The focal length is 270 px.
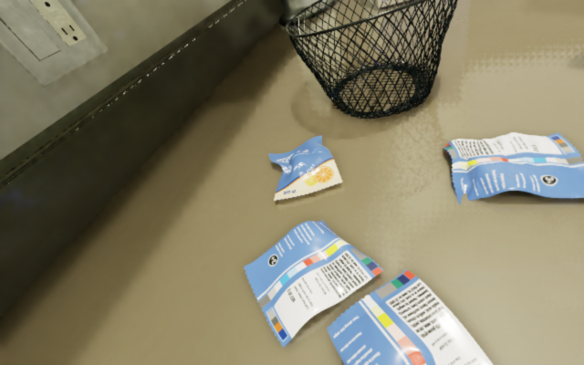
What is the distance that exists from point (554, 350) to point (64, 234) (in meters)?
0.457

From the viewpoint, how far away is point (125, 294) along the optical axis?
0.804ft

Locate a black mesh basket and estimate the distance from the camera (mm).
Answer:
[445, 23], 241 mm

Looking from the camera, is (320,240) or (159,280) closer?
(320,240)

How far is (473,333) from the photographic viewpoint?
0.476 ft

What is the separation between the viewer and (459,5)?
456 millimetres

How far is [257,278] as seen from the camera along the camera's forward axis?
8.14 inches

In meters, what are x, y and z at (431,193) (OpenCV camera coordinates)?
(0.112, 0.009, 0.214)

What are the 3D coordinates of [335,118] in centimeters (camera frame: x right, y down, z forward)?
(5.5, -8.1, 33.6)

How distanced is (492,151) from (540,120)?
62mm

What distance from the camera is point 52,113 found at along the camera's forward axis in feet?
1.109

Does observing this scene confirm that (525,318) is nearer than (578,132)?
Yes

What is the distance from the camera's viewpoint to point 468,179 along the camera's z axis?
0.686ft

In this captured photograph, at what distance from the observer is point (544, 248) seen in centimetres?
16.2

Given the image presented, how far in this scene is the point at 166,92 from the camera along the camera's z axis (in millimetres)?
465

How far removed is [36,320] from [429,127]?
43.1 cm

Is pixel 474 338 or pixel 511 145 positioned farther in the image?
pixel 511 145

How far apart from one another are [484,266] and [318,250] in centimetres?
10.5
